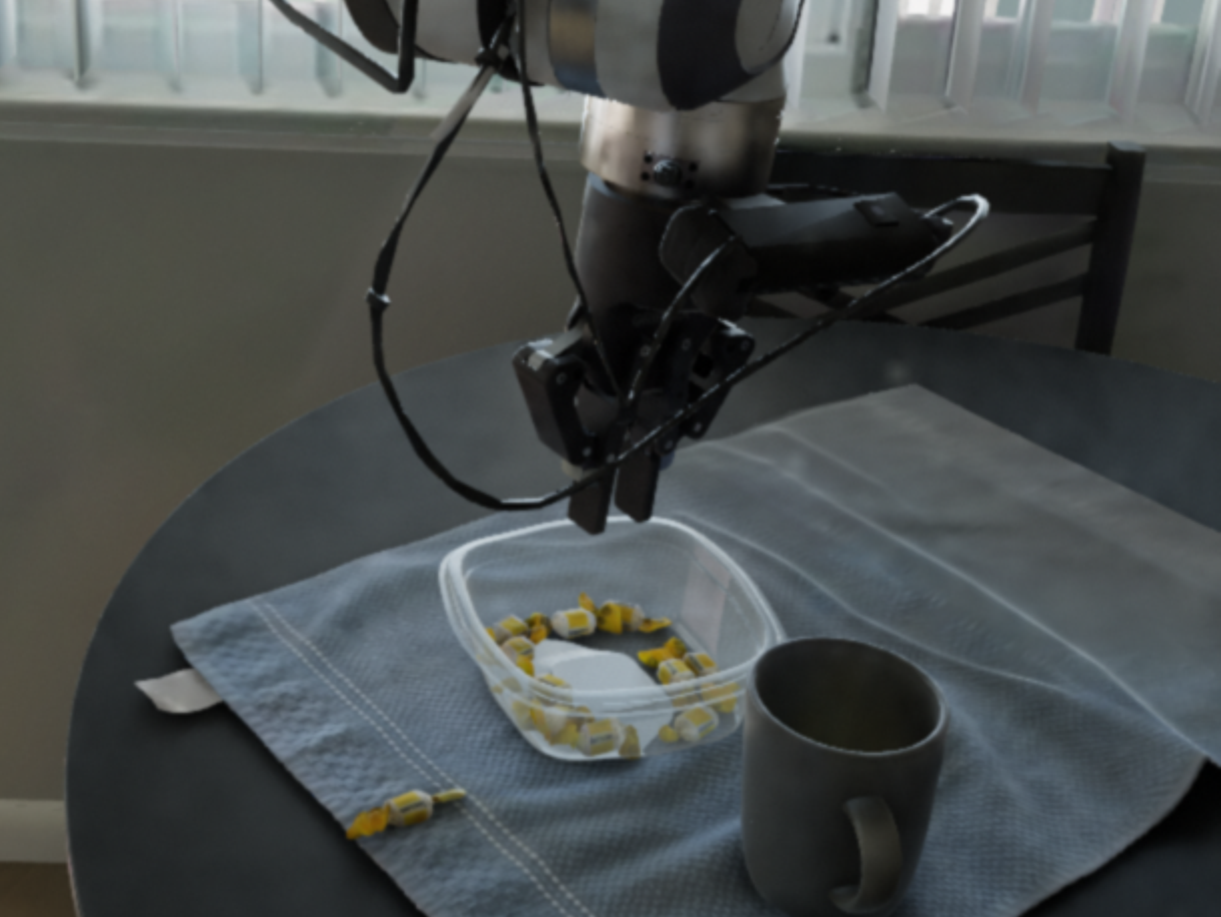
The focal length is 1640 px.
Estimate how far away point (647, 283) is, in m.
0.732
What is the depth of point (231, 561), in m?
1.018
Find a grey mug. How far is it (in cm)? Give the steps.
Location: (851, 851)
Edges: (742, 778), (936, 787)
Size in the image = sqrt((936 - 742)**2 + (787 - 778)**2) = 194 px
Actual size ~ 8.5 cm
Depth = focal length * actual size / size in the image = 1640 * 8.5 / 194 = 71.9 cm
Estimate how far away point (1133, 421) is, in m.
1.264
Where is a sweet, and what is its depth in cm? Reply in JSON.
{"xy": [421, 801], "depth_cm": 79.7}
